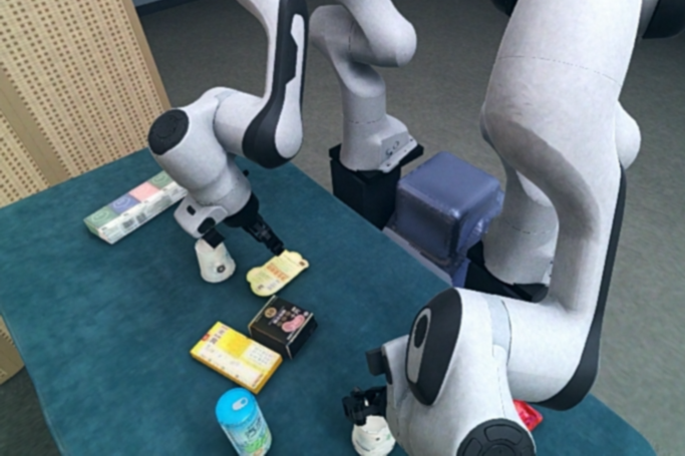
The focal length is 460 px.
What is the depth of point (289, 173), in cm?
124.2
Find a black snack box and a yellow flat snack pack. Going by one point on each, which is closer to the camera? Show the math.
Black snack box: at (293, 326), depth ≈ 85.3 cm
Yellow flat snack pack: at (262, 285), depth ≈ 95.9 cm
Depths: 85.3 < 95.9
Answer: black snack box
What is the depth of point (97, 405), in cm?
79.5
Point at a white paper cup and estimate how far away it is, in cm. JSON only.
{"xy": [220, 266], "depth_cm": 96.4}
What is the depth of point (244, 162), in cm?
127.6
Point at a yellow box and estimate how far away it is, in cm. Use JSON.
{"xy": [215, 351], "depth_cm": 84.6}
